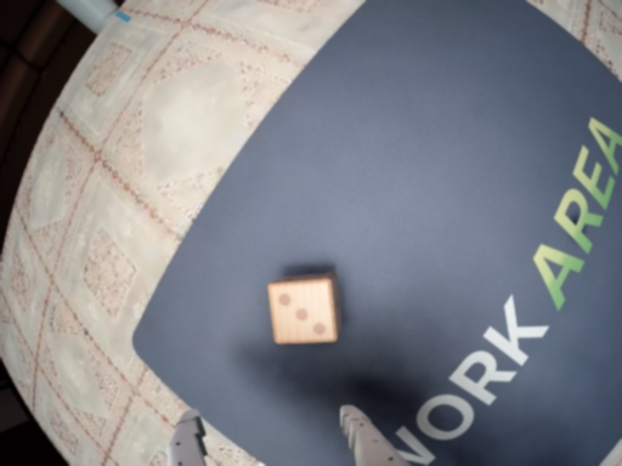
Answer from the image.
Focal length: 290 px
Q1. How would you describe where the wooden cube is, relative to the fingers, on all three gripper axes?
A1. right 1 mm, up 42 mm and forward 25 mm

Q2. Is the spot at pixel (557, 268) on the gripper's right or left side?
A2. right

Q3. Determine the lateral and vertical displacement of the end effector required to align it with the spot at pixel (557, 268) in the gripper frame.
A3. right 146 mm and up 49 mm

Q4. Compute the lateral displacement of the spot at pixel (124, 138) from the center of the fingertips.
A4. left 146 mm

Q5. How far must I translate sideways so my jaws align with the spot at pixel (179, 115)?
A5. left 92 mm

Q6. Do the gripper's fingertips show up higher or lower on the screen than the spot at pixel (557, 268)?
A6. lower

